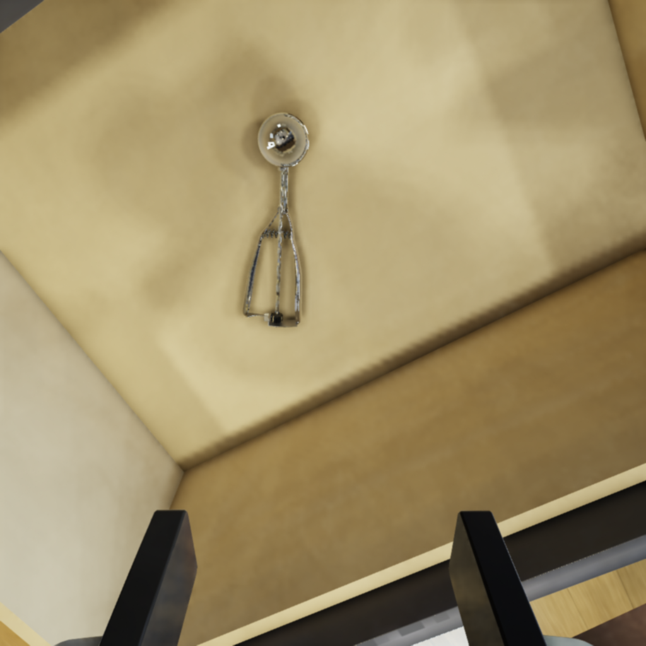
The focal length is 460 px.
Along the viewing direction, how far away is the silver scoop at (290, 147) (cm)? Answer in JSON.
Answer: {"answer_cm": 41.5}
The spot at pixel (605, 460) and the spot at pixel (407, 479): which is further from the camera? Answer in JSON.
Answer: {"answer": "spot at pixel (407, 479)"}
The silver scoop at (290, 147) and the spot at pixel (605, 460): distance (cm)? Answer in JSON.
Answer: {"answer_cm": 34.6}
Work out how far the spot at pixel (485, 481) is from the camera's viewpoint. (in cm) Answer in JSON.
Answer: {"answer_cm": 31.9}
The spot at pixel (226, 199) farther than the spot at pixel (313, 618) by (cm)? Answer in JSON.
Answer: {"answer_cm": 12.9}
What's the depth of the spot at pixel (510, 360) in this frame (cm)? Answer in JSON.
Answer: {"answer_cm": 42.1}
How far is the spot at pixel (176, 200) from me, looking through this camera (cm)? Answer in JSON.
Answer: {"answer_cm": 44.2}
